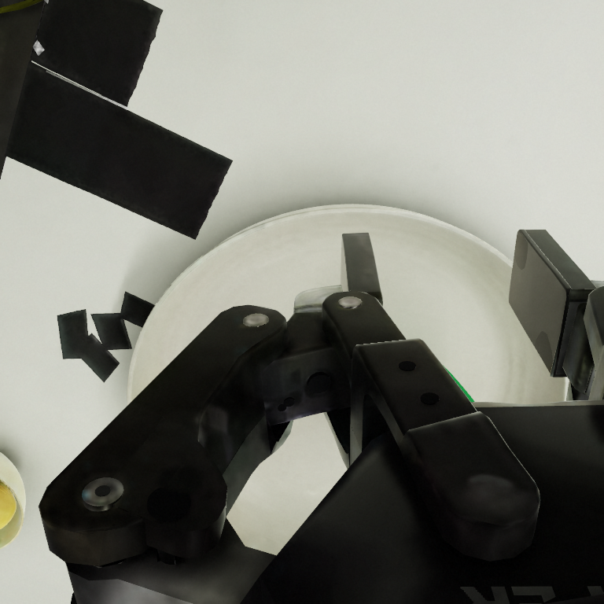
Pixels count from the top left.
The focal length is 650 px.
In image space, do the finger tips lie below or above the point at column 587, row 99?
below
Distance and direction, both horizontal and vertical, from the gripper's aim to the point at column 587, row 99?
right: 10.5 cm, then up: 0.8 cm
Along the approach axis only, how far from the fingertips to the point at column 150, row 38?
17.6 cm
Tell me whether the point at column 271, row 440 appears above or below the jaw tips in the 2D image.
below
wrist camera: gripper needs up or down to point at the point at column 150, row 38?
up
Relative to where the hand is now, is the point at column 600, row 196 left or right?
right
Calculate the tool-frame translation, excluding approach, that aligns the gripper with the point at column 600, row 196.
right: 12.2 cm, then down: 4.2 cm
